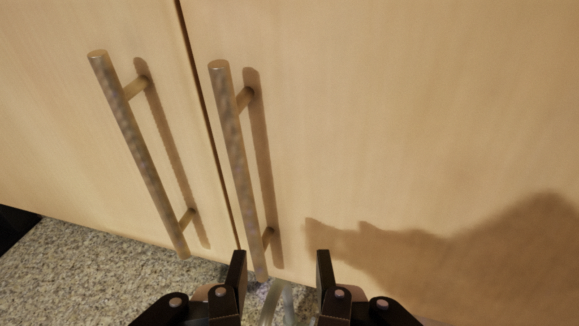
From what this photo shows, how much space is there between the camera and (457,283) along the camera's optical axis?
0.958 feet

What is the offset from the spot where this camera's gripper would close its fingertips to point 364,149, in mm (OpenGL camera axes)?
(55, 68, -32)

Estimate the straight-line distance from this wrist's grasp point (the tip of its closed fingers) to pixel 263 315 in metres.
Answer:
0.442

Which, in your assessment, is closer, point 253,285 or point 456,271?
point 456,271

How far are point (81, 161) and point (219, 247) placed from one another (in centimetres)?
16.6

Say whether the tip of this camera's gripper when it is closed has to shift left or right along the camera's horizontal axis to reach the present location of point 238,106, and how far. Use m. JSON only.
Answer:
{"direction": "left", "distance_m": 0.027}

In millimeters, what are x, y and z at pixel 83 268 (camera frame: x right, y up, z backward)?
(-644, -329, -1096)

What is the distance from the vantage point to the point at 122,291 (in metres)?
1.029

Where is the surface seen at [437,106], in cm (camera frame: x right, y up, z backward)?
(8.4, 3.2, -19.9)

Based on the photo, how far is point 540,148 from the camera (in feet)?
0.641

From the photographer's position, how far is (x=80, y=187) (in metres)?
0.393

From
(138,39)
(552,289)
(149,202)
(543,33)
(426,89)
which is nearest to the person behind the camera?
(543,33)

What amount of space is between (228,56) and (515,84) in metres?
0.162

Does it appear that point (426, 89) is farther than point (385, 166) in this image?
No

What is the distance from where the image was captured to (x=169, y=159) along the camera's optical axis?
30.9cm

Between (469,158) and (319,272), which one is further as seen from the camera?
(469,158)

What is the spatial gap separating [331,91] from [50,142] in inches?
11.84

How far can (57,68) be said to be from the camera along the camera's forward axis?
0.280 m

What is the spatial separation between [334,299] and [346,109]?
0.380ft

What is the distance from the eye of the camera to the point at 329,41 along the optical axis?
0.639 ft

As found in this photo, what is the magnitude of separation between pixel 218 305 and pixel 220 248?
0.239m

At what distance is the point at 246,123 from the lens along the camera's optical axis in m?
0.253

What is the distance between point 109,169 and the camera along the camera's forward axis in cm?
35.0

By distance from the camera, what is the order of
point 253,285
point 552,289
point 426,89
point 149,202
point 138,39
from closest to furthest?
point 426,89 → point 138,39 → point 552,289 → point 149,202 → point 253,285

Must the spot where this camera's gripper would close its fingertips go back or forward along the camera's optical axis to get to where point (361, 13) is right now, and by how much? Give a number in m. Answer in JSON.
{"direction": "back", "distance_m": 0.022}

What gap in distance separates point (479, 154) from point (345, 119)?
83 mm

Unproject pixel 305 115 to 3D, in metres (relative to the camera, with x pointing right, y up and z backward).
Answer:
(0.010, 0.032, -0.232)
